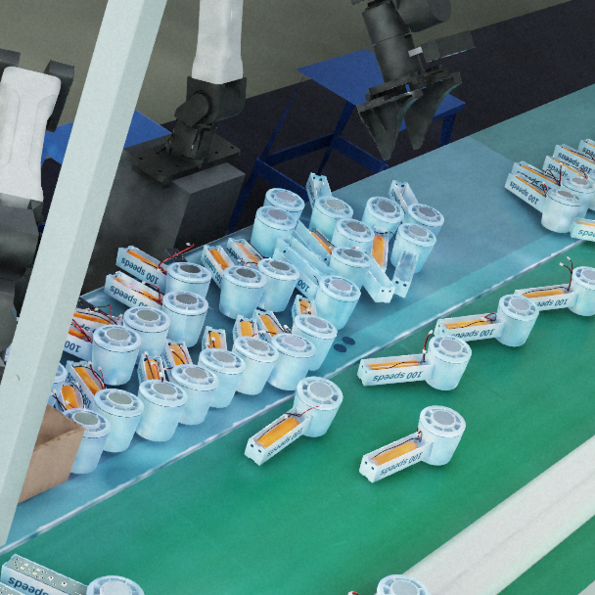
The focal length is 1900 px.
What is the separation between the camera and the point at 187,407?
2304 mm

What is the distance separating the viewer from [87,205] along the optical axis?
1.799 metres

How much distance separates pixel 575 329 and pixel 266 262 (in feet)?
1.726

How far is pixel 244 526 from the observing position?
7.216 ft

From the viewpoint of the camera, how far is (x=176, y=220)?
2.870 m

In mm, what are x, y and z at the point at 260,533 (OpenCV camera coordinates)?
(-42, 273, 2197)

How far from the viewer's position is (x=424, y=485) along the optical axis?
2.382 metres

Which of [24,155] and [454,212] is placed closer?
[24,155]

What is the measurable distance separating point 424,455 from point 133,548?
46.0cm

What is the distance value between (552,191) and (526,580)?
3.231 ft

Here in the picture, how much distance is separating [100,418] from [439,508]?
17.77 inches

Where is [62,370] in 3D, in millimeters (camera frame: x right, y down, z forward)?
(-279, 86, 2255)

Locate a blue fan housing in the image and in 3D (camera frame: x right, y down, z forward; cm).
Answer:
(168, 281), at (-17.0, -2.1, 251.3)

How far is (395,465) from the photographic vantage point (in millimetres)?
2365

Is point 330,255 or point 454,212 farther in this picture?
point 454,212

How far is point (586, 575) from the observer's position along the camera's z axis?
2.326 m

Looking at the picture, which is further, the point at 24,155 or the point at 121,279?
the point at 121,279

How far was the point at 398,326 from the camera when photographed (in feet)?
8.835
